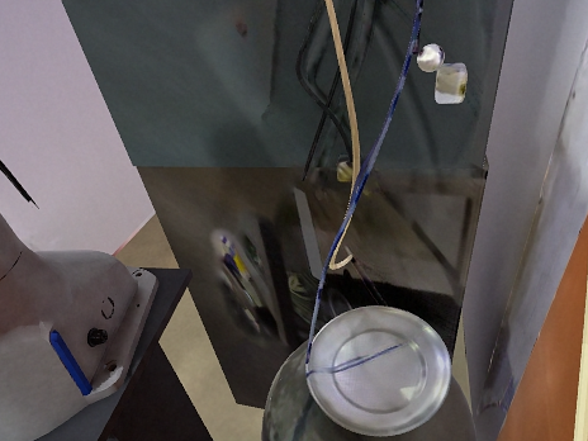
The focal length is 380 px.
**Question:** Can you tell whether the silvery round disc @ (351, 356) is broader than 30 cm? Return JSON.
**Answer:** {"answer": false}

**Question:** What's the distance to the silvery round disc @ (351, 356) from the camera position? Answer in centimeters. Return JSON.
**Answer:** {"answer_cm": 63.1}

